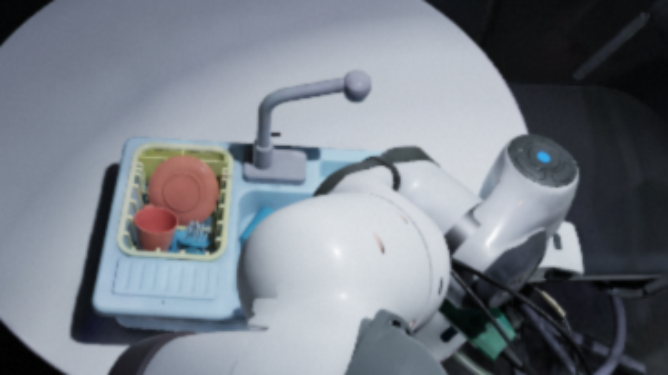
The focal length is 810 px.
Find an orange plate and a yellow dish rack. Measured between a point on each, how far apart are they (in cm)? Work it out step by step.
Orange plate: at (193, 184), depth ≈ 110.3 cm
Yellow dish rack: at (148, 159), depth ≈ 111.4 cm
Offset across the image ≈ 7.2 cm
Depth offset = 111.4 - 110.3 = 1.1 cm
Straight-line distance = √(offset across the image² + depth offset²) = √(7.2² + 1.1²) = 7.3 cm
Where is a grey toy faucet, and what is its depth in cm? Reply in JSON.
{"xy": [293, 170], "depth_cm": 109.5}
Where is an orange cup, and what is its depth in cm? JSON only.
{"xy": [146, 221], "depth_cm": 108.7}
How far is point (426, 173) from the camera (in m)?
0.80
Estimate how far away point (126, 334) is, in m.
1.05
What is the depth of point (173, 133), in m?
1.28
